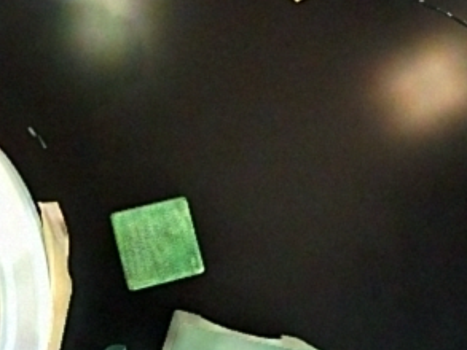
fingertip distance (the spot at (40,7)):
7 inches.
the spot at (192,177) target offset from the jaw tips:
0 inches to the right, 1 inch up and 3 inches forward.
